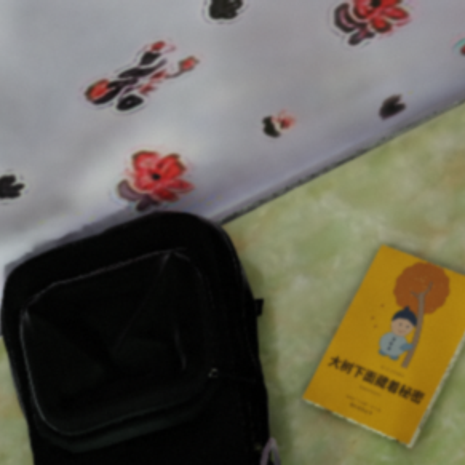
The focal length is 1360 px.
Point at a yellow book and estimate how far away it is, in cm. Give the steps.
Position in the image: (433, 323)
Edge pixels: (356, 424), (435, 265)
Apparent size = √((435 - 356)² + (424 - 265)²) = 178 px
True size ≈ 20.7 cm
Distance = focal length × true size / apparent size = 1360 × 20.7 / 178 = 158.2 cm
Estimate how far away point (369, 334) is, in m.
1.563
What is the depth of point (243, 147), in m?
1.612
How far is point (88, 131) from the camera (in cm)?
148.2
